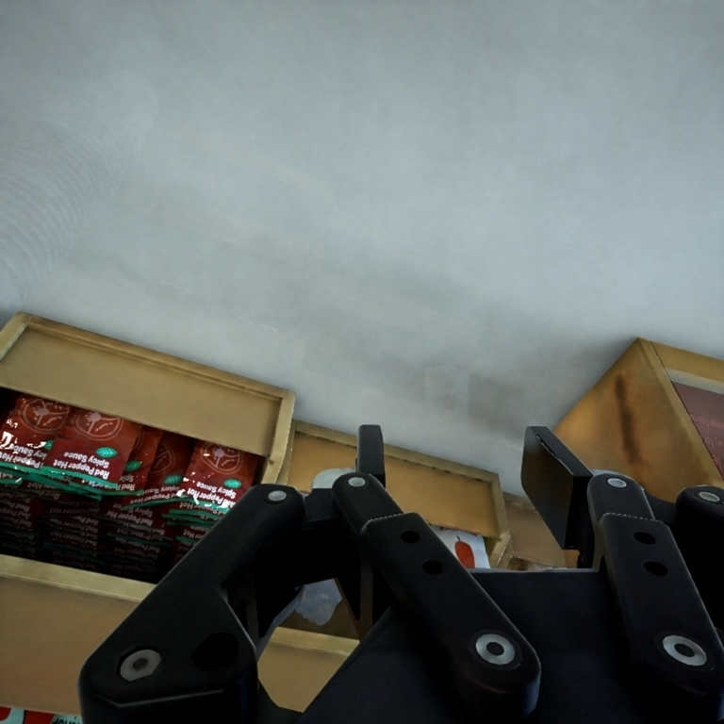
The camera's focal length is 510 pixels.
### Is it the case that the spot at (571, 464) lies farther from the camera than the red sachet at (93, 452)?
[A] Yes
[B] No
B

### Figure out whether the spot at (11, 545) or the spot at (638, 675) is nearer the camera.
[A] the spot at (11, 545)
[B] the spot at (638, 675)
B

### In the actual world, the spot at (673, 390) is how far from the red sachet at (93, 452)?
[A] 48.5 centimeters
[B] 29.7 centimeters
B

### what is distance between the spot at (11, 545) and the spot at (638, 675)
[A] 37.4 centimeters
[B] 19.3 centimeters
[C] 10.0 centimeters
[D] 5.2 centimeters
A

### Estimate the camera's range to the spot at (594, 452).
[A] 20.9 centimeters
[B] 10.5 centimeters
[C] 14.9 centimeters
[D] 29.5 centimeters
D

